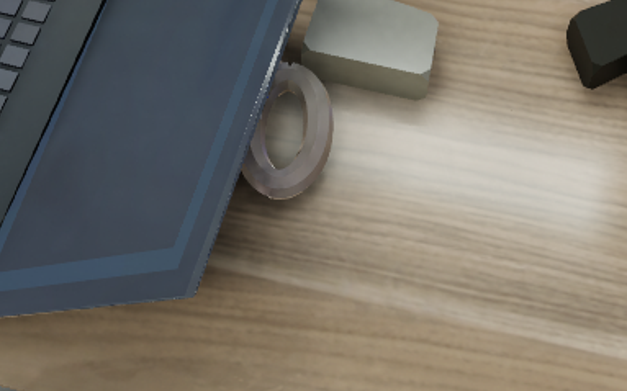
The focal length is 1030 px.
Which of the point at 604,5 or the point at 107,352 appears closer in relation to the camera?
the point at 107,352

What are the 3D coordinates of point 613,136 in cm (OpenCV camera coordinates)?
(16.3, -3.2, 56.0)

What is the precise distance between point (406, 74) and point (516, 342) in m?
0.15

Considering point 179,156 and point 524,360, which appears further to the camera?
point 524,360

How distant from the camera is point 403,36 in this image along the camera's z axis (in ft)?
1.84

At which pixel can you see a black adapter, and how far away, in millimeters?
[599,49], 561 millimeters

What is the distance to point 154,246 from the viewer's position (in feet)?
1.44

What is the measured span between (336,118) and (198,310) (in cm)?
13.2

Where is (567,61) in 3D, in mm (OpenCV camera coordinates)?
(144, -76, 585)

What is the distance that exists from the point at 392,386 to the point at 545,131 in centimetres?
17.0

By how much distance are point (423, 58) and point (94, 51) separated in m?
0.18

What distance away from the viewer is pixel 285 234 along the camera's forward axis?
533 mm

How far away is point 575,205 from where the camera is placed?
0.54m

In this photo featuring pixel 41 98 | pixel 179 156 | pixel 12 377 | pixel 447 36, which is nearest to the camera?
pixel 179 156

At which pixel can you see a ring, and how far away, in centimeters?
[284,180], 53.0 centimeters

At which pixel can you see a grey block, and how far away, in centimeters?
(360, 23), 56.6 centimeters

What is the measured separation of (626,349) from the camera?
501 millimetres

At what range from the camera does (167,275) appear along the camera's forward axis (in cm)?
42.5

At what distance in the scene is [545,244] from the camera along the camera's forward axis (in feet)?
1.74

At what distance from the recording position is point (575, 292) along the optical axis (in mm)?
516
